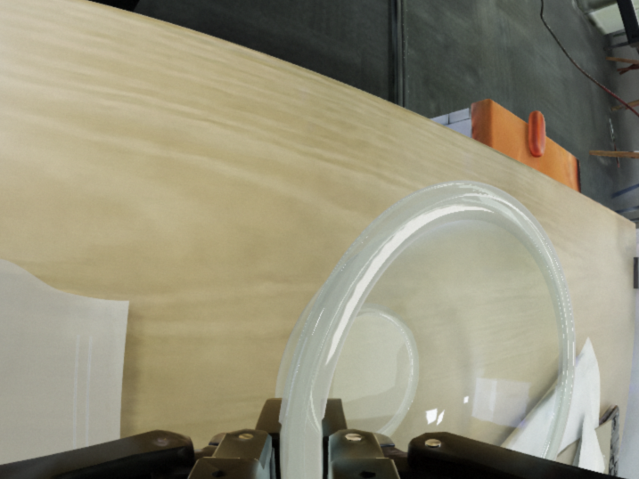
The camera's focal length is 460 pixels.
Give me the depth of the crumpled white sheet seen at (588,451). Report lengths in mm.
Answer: About 360 mm.
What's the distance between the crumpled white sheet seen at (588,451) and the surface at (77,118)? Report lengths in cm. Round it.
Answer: About 49 cm.
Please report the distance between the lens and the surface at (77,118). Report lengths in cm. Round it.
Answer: About 16 cm.
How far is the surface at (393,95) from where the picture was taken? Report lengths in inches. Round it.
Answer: About 52 in.
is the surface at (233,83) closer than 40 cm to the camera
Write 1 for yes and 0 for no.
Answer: 1
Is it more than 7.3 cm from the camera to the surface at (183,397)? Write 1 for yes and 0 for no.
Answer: 1
